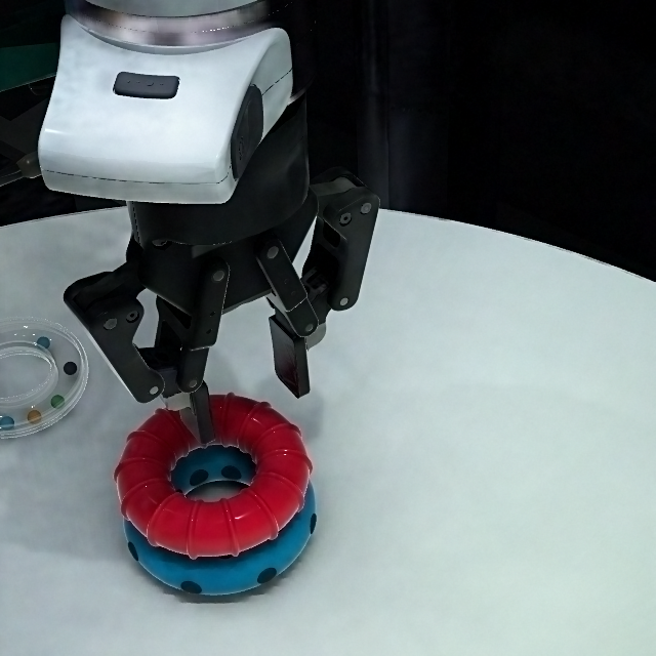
* **the clear ring @ x=28, y=416 depth (from camera) (cm):** 71.3
* **far object pixel x=368, y=358 vs the red ring @ x=276, y=488:** pixel x=368, y=358
* **pixel x=569, y=521 camera range (cm):** 67.6
* **farther item, pixel x=244, y=26 vs pixel x=40, y=53:** pixel x=40, y=53
* **pixel x=160, y=249 camera range (cm):** 52.6
* **Euclidean pixel x=244, y=26–the red ring @ x=276, y=488 (cm):** 25.3
